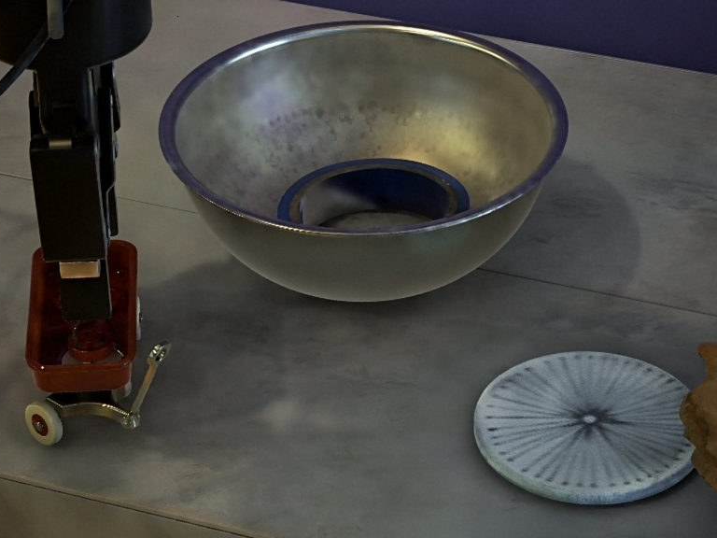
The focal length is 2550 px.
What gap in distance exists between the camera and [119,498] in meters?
1.121

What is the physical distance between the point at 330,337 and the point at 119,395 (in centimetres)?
10.9

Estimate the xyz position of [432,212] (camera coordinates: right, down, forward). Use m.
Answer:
(0.037, -0.028, 1.285)

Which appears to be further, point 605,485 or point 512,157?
point 512,157

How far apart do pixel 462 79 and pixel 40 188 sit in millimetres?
320

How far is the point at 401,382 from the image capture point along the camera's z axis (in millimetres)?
1187

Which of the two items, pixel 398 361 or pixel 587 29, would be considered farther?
pixel 587 29

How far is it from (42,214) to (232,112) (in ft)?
0.828

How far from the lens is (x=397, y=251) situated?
1169mm

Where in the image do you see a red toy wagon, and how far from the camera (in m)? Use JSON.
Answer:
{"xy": [87, 396], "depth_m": 1.147}

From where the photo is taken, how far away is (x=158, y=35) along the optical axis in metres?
1.459

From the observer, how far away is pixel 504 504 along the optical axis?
1.114m

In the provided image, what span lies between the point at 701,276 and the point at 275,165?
0.225 m

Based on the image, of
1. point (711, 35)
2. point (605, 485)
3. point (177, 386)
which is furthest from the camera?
point (711, 35)

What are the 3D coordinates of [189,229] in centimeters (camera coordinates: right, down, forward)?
(-8.6, -2.0, 129.5)

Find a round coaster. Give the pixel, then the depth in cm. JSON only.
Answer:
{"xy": [588, 428], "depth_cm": 114.4}

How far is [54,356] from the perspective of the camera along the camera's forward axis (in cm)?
116.3

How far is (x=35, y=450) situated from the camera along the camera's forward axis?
3.771ft

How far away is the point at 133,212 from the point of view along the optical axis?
1308 millimetres

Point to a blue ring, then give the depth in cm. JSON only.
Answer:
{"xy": [429, 191], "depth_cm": 128.0}

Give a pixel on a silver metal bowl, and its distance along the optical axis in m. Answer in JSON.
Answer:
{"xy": [434, 114], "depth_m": 1.316}
